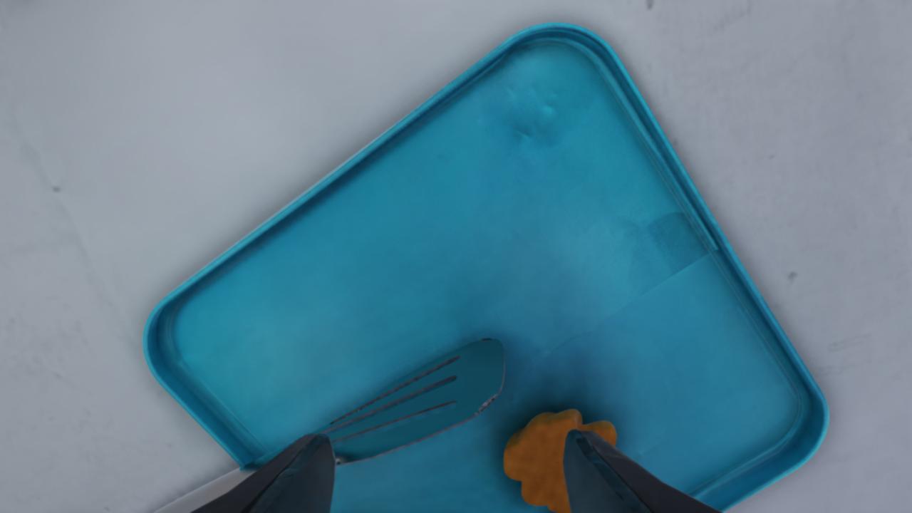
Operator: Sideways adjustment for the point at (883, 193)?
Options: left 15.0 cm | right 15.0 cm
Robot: right 15.0 cm
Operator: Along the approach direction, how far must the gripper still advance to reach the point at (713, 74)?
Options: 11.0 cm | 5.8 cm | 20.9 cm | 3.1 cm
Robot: 11.0 cm
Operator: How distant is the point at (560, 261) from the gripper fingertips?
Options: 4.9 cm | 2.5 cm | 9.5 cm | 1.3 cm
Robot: 9.5 cm
